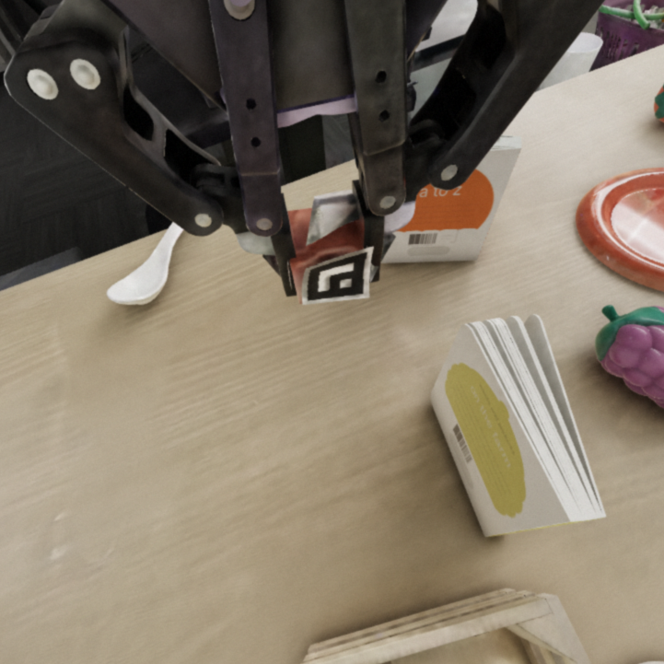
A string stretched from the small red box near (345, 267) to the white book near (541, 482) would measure 110 millimeters.
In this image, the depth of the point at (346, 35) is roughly 82 millimeters.
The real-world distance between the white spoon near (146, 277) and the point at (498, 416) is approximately 310 millimeters.
